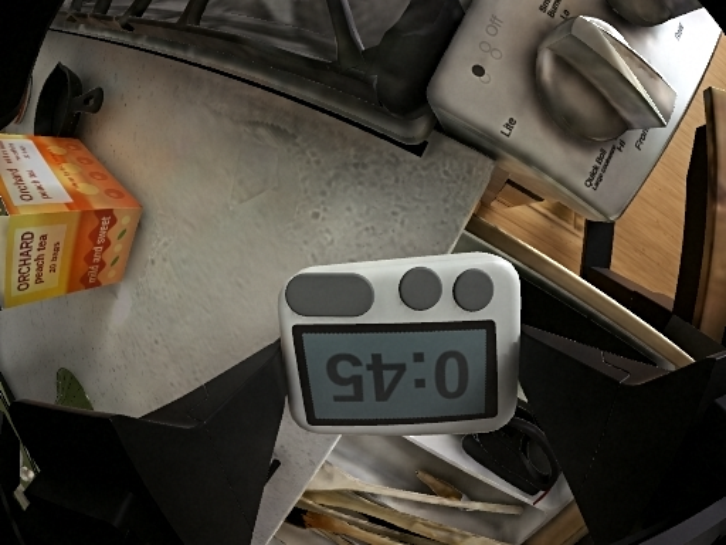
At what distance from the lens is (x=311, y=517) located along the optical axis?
14.72 inches

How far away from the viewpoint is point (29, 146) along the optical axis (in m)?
0.195

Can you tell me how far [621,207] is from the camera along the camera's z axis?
0.463 feet

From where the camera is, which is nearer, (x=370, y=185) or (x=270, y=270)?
(x=370, y=185)

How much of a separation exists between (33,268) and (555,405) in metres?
0.274

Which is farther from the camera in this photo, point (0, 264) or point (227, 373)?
point (0, 264)

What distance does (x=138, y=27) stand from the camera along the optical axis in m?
0.171

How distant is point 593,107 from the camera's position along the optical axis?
116 mm

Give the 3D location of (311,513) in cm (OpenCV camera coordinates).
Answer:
(-6.2, 28.7, 37.3)

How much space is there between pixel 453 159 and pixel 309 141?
2.96 inches

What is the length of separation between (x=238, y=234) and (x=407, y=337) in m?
0.143

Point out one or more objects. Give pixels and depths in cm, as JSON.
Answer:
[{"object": "digital timer", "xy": [342, 366], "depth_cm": 10.2}, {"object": "wooden utensil", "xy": [397, 535], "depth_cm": 34.5}, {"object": "drawer", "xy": [687, 338], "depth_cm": 25.5}, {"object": "wooden spoon", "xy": [346, 501], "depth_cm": 34.3}, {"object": "range knob", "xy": [576, 90], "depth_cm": 11.4}]

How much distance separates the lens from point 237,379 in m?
0.081

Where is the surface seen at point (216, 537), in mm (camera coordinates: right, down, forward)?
(-29, 53, 56)

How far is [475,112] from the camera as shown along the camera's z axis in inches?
5.15

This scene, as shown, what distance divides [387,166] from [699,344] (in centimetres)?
32.2

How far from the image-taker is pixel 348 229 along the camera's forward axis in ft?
0.608

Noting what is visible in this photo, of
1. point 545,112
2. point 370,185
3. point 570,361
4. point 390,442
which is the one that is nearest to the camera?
point 570,361
